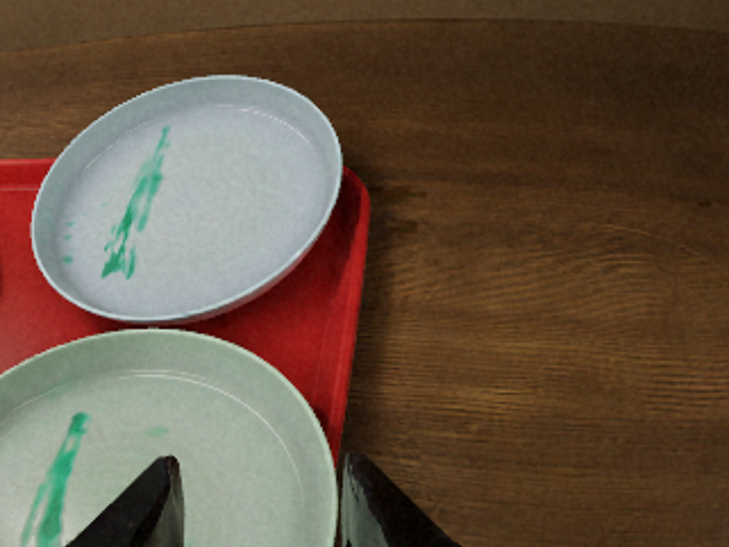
The estimated depth of the spot at [375, 441] from the camera is 23.8 centimetres.
From the lens, the light blue plate near [244, 196] is about 32.2 centimetres away.
The z-distance from the camera to the spot at [375, 305] is 28.6 centimetres.
Of the spot at [355, 293] and the spot at [278, 76], the more remote from the camera is the spot at [278, 76].
